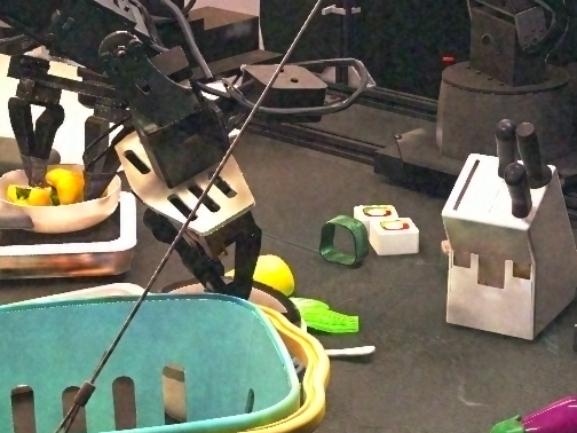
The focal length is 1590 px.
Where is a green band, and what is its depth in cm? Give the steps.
Pixel: (358, 229)
Edges: (344, 215), (344, 265)
Size in the image = 265 - 215 = 50 px
Real size: about 4.4 cm
Depth = focal length * real size / size in the image = 1590 * 4.4 / 50 = 139.9 cm
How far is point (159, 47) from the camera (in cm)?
103.5
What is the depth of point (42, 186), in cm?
145.7
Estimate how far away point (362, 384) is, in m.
1.18
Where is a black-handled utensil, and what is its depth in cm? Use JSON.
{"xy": [531, 150], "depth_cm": 117.1}
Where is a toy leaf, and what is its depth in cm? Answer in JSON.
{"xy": [348, 324], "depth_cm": 126.3}
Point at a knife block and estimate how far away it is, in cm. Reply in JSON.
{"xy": [504, 257], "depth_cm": 121.7}
